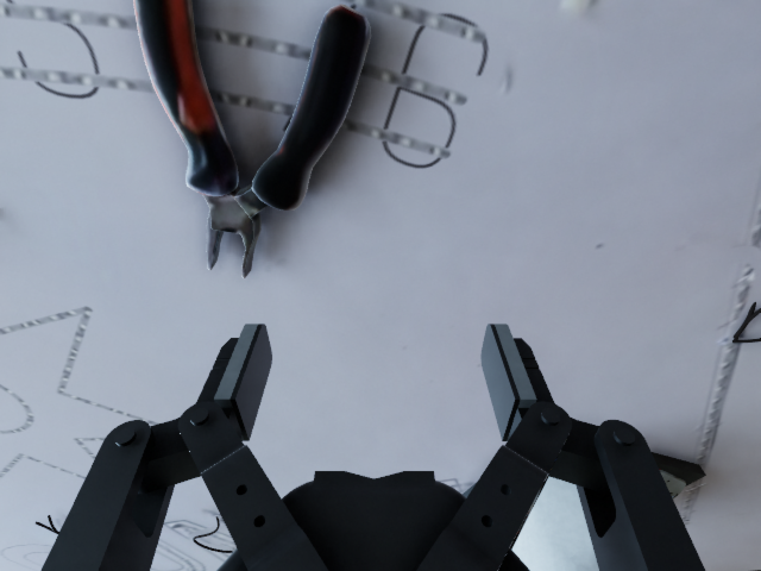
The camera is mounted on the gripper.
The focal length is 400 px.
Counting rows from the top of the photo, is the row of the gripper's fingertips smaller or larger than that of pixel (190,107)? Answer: Larger
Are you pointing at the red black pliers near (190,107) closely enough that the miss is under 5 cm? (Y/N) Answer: N
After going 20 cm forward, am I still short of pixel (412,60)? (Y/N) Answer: N
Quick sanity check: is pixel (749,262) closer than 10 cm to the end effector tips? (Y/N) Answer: N
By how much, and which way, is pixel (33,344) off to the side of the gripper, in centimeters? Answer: Left: 28.5 cm
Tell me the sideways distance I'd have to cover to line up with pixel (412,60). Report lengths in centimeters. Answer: Right: 1.8 cm
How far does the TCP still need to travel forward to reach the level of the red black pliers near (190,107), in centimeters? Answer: Approx. 9.0 cm
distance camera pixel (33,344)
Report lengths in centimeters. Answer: Approx. 32.8 cm
